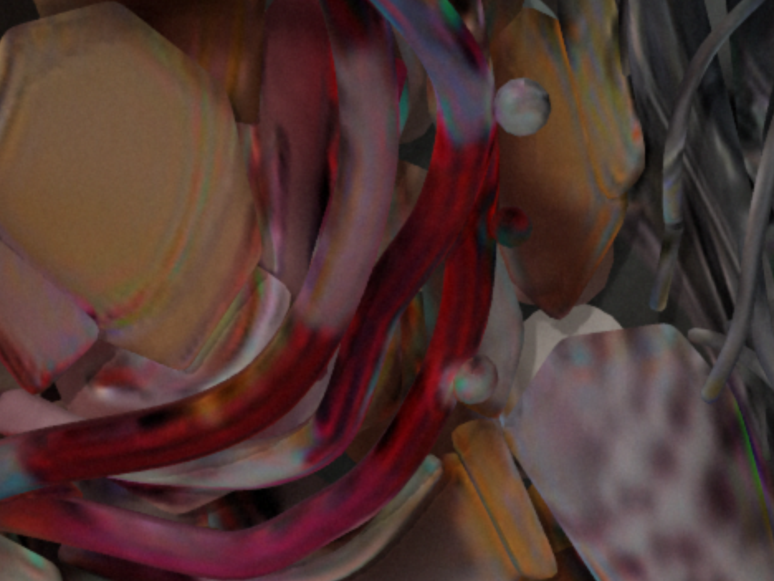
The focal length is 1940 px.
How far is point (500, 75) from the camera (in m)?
0.362
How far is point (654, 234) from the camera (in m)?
0.377
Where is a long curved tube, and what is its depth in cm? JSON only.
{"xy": [90, 537], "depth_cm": 33.3}
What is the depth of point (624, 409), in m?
0.346
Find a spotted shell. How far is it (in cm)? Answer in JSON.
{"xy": [672, 555], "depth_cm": 34.0}
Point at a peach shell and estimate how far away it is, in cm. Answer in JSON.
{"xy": [80, 176], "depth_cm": 34.1}
